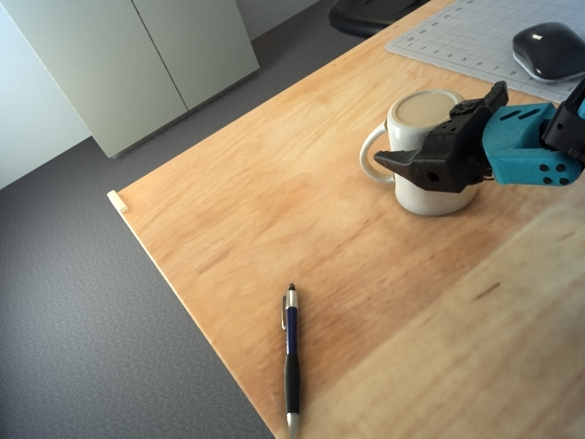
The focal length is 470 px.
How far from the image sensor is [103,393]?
4.386 ft

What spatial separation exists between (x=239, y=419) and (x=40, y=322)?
88.9 centimetres

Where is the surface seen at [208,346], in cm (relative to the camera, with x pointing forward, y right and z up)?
(134.5, -24.0, -36.5)

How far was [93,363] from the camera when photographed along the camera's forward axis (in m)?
1.426

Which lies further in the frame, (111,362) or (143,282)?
(143,282)

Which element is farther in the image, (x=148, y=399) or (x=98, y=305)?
(x=98, y=305)

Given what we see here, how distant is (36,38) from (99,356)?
4.224 ft

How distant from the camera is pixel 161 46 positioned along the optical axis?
2.140 metres

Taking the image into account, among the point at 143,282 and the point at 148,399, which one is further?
the point at 143,282

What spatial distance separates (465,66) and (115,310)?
134.6cm

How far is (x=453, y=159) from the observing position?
33.6 cm

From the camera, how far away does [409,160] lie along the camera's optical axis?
0.363 m

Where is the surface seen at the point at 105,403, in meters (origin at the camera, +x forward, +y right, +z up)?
(1.310, -0.521, -0.515)

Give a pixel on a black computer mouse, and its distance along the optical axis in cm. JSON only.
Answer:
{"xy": [552, 44], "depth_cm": 53.7}

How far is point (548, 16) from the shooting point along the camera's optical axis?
2.110 ft

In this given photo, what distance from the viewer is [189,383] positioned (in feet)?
4.191

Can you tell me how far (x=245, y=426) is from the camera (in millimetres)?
1144

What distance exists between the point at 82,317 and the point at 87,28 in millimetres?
1187
